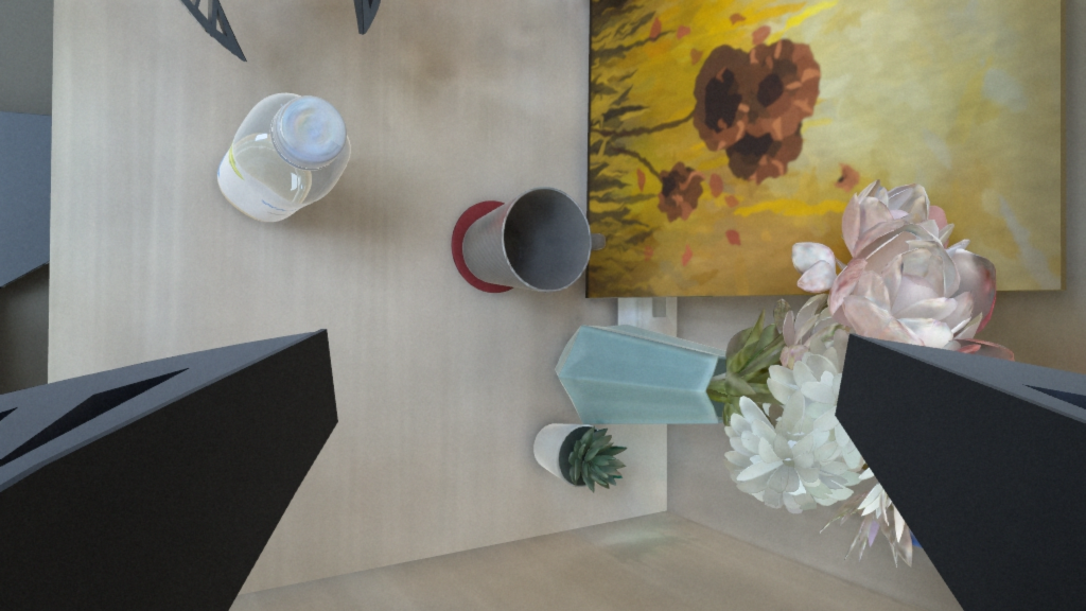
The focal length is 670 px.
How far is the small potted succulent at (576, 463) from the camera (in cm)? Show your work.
Actual size ≈ 5.8 cm
Opposite edges: (570, 485), (589, 425)
Size in pixels = √((589 − 570)² + (485 − 425)²) = 63 px
Depth = focal length × actual size / size in pixels = 670 × 5.8 / 63 = 61.7 cm
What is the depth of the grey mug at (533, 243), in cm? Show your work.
Actual size ≈ 10.8 cm
Opposite edges: (487, 282), (580, 206)
Size in pixels = √((580 − 487)² + (282 − 206)²) = 120 px
Depth = focal length × actual size / size in pixels = 670 × 10.8 / 120 = 60.3 cm
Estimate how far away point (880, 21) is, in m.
0.487
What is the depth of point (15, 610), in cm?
3.5
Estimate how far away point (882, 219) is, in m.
0.380
